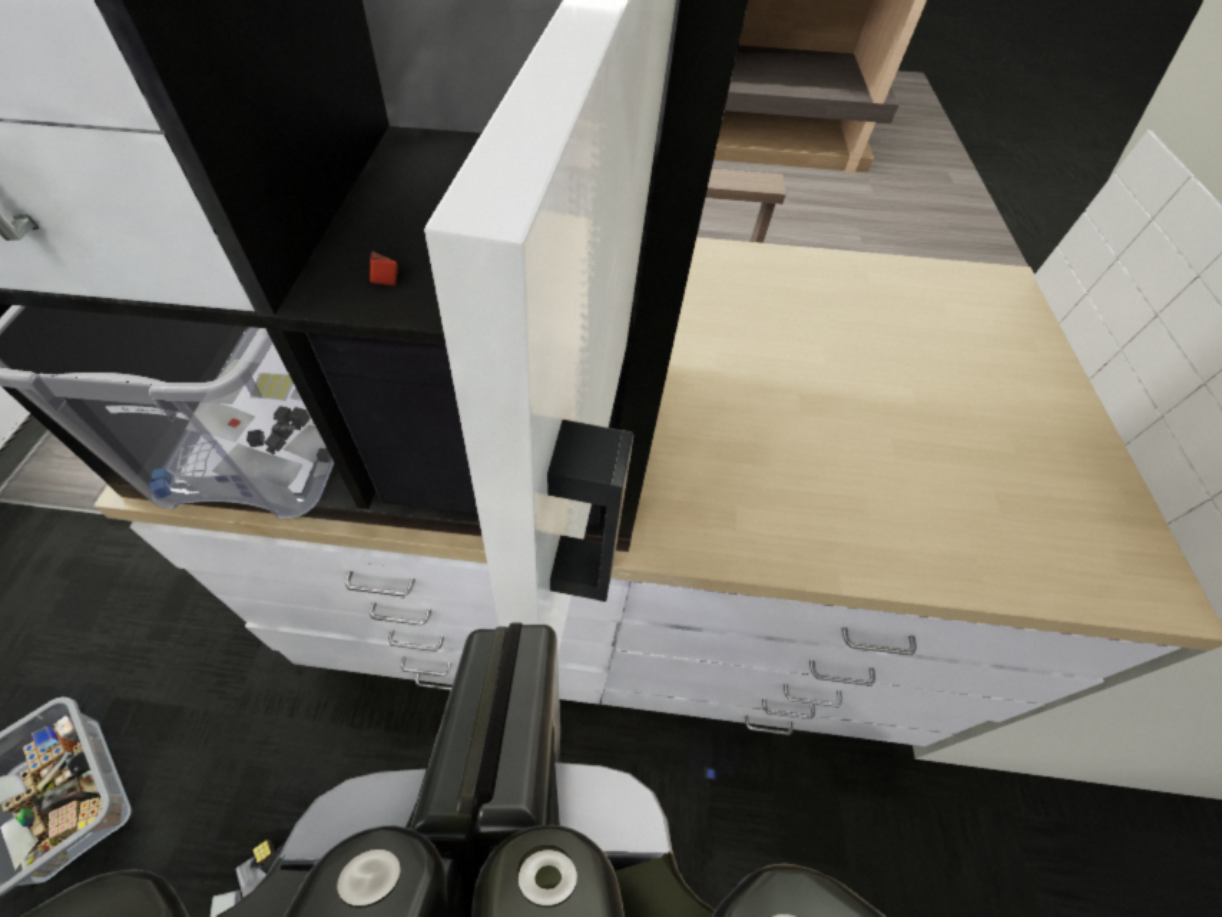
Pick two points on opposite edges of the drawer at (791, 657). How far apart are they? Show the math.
Physical size: about 78.7 cm
Edges: (617, 636), (1075, 692)
Size in pixels = sqrt((1075 - 617)^2 + (692 - 636)^2) = 461 px
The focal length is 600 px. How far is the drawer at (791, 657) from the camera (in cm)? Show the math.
Depth = focal length * physical size / size in pixels = 600 * 78.7 / 461 = 102.4 cm
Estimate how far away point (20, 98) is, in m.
0.420
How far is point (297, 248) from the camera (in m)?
0.590
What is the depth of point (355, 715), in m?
1.545
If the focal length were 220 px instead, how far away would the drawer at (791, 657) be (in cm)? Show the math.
Depth = focal length * physical size / size in pixels = 220 * 78.7 / 461 = 37.6 cm
